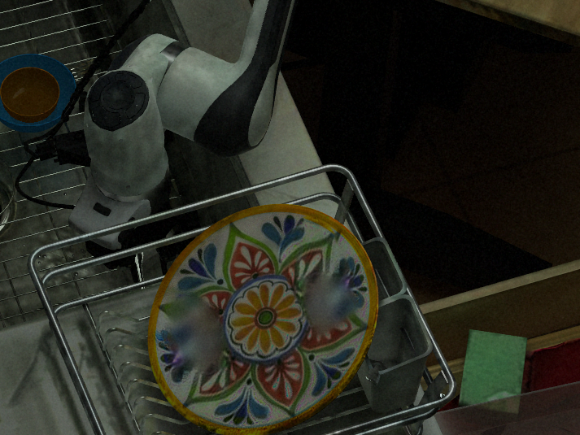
Checking the orange bowl at <25, 93> against point <37, 403>, the one with less depth is point <37, 403>.
Between the metal dish rack at <422, 413> and point <448, 271>, the one that comes first in depth is the metal dish rack at <422, 413>.
The painted plate at <254, 317> lies at roughly 3.22 metres from the camera.
